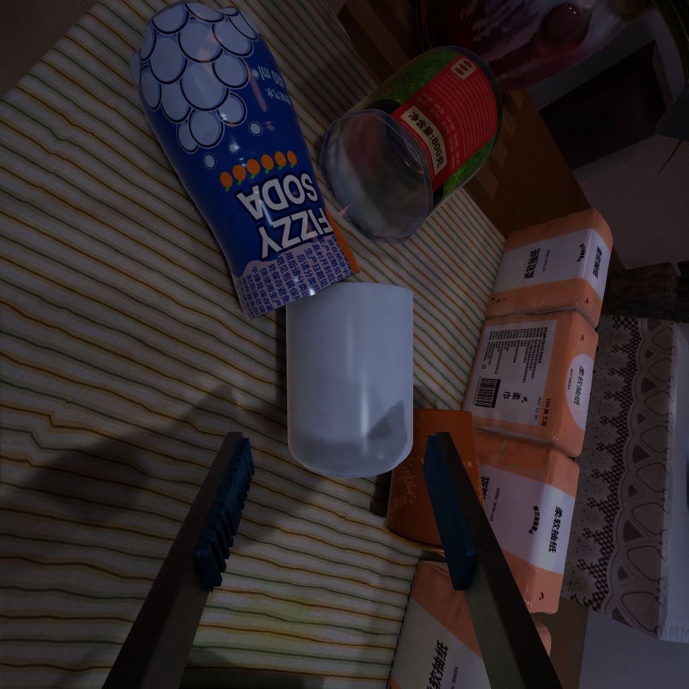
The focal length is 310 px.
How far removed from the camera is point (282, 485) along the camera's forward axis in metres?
0.201

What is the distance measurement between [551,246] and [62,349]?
1.256ft

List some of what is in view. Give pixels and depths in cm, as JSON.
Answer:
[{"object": "white cup", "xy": [356, 434], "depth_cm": 15.0}, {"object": "orange tissue pack", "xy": [542, 271], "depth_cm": 30.1}, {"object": "blue soda bottle", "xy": [239, 126], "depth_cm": 12.9}]

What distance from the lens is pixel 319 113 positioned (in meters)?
0.227

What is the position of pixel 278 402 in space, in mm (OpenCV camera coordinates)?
(-43, 37, 202)

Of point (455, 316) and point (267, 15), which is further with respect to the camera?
point (455, 316)

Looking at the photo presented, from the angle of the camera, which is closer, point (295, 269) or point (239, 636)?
point (295, 269)

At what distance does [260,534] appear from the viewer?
0.631 ft

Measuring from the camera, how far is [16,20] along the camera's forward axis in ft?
2.263

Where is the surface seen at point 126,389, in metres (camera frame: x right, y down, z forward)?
(-0.110, 0.023, 0.158)

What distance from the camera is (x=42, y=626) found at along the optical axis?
138 mm

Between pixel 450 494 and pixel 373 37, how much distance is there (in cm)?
38.1

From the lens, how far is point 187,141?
132 mm

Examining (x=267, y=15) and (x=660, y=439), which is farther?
(x=660, y=439)

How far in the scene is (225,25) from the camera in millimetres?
124

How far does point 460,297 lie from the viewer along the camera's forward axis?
31.0cm

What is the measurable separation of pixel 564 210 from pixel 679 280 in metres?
0.600

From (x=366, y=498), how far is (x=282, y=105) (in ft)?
0.813
